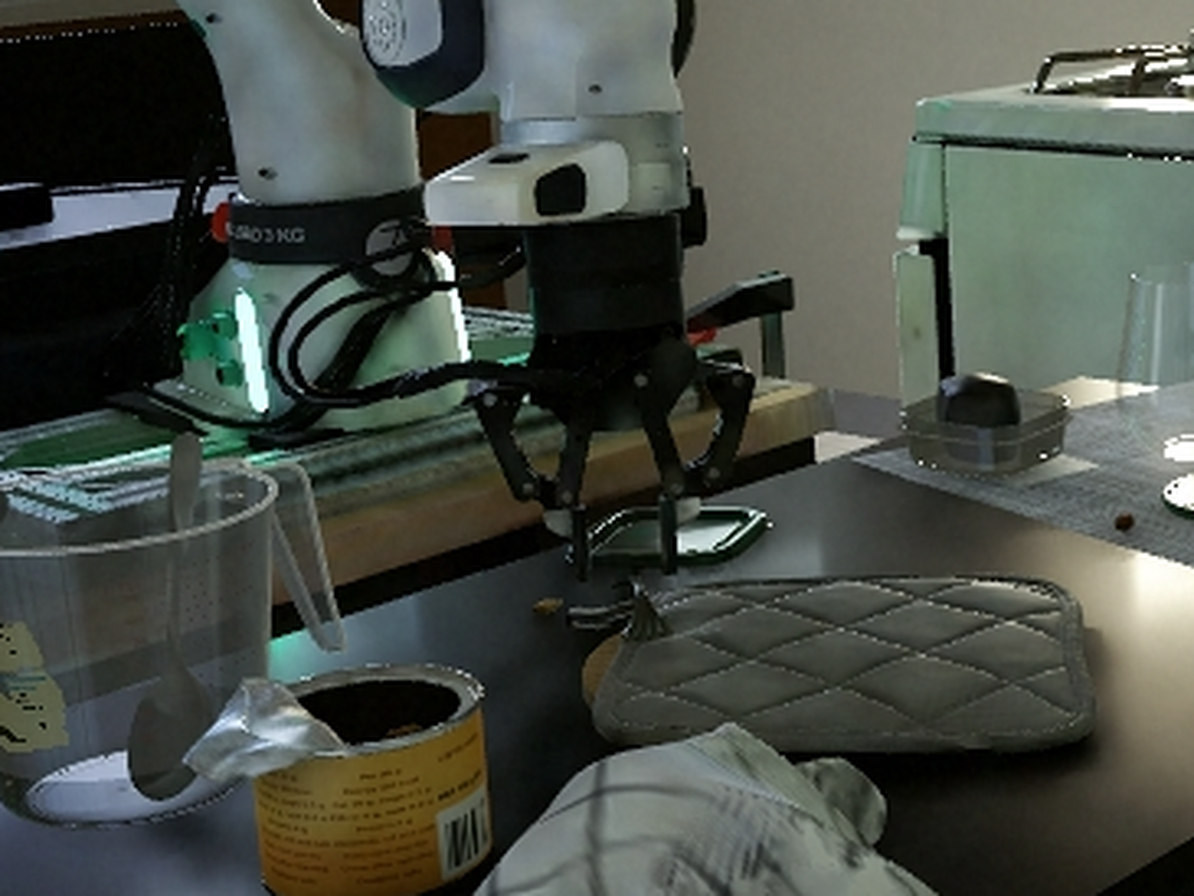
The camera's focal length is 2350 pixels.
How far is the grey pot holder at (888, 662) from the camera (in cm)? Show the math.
True size ≈ 20.7 cm
Edge pixels: (612, 663), (1085, 663)
Apparent size = 1085 − 612 = 473 px
Distance = focal length × true size / apparent size = 2350 × 20.7 / 473 = 102.8 cm
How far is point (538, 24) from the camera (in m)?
1.09
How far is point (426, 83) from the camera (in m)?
1.14
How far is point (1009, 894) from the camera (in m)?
0.82
